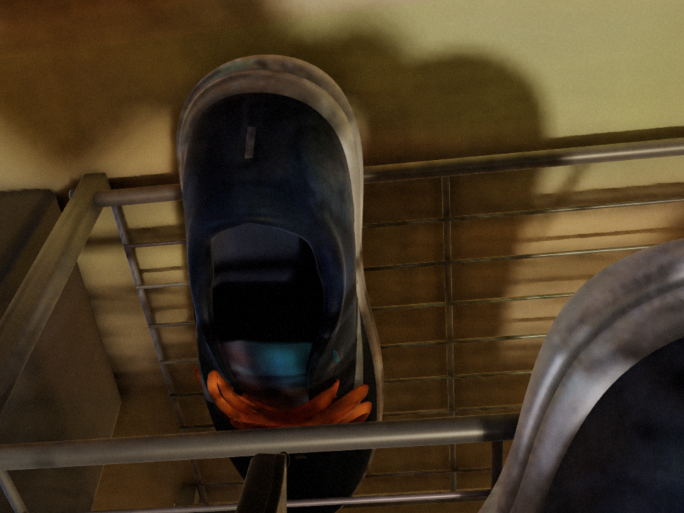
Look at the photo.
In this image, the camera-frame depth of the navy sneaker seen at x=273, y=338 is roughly 0.486 meters.
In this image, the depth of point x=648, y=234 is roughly 0.506 meters.
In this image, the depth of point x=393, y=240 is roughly 0.510 meters.
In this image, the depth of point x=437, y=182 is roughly 0.487 meters.
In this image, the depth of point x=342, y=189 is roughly 0.375 meters.
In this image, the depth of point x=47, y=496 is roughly 0.444 meters.
